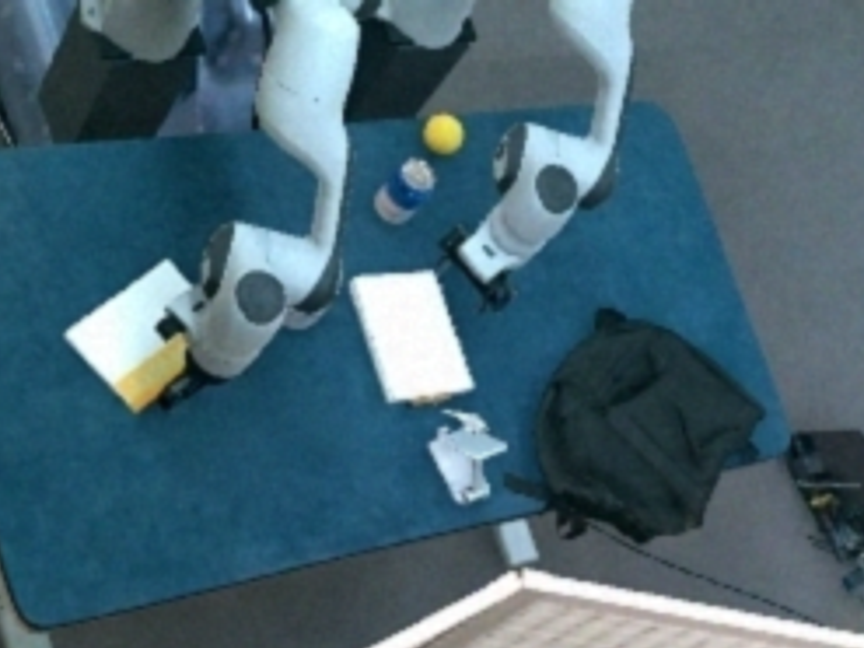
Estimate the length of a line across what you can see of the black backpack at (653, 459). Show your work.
True size ≈ 34.2 cm
Endpoints: (549, 385), (710, 500)
Apparent size = sqrt((710 - 549)^2 + (500 - 385)^2) = 198 px
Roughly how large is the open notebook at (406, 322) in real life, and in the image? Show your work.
True size ≈ 21.0 cm
Endpoints: (390, 273), (431, 395)
Apparent size = sqrt((431 - 390)^2 + (395 - 273)^2) = 129 px
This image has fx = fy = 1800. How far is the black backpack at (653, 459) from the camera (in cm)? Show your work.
Depth = focal length * true size / apparent size = 1800 * 34.2 / 198 = 310.9 cm
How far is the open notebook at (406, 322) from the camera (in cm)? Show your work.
Depth = focal length * true size / apparent size = 1800 * 21.0 / 129 = 293.0 cm
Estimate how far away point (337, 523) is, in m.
2.721
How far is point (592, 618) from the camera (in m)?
1.781
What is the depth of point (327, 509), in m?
2.719
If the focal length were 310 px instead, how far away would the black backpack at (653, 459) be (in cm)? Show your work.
Depth = focal length * true size / apparent size = 310 * 34.2 / 198 = 53.5 cm
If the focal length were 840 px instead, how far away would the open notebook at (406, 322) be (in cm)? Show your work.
Depth = focal length * true size / apparent size = 840 * 21.0 / 129 = 136.7 cm
